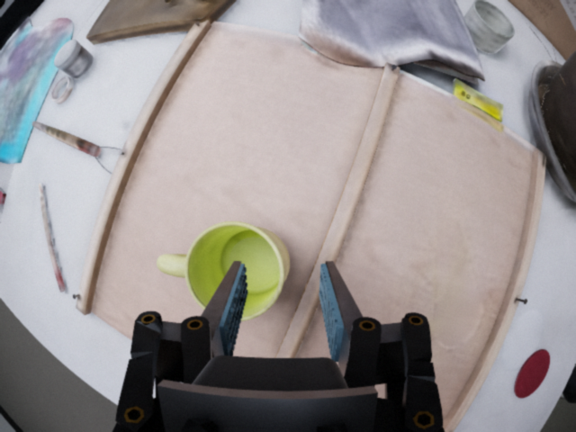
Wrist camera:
<question>Operator check: the yellow rectangle at (477, 98) left or right of TCP?</question>
<answer>right</answer>
<question>How far am I from the thin stick at (57, 271), measured at the fingertips? Answer in cm.</question>
<answer>38.5 centimetres</answer>
<question>In the wrist view, how should the gripper be shifted to sit in line with the grey pot saucer at (545, 146)? Answer in cm.</question>
<answer>37.2 centimetres to the right; 10.9 centimetres up</answer>
